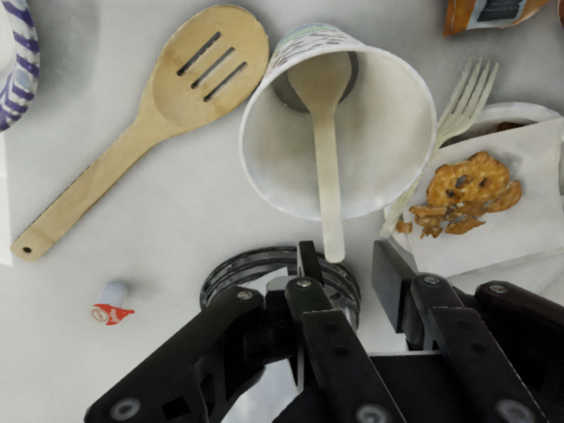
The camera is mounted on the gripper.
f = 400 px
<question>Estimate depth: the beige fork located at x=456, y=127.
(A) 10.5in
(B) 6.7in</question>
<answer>A</answer>
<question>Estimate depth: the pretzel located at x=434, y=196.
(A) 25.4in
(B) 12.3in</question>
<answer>B</answer>
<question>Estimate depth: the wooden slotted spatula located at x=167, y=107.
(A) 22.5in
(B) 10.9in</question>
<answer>B</answer>
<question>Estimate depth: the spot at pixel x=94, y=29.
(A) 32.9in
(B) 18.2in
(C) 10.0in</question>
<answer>C</answer>
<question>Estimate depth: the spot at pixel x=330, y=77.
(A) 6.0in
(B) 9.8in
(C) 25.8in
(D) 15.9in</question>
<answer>B</answer>
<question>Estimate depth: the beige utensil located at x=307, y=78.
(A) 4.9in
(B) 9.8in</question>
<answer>B</answer>
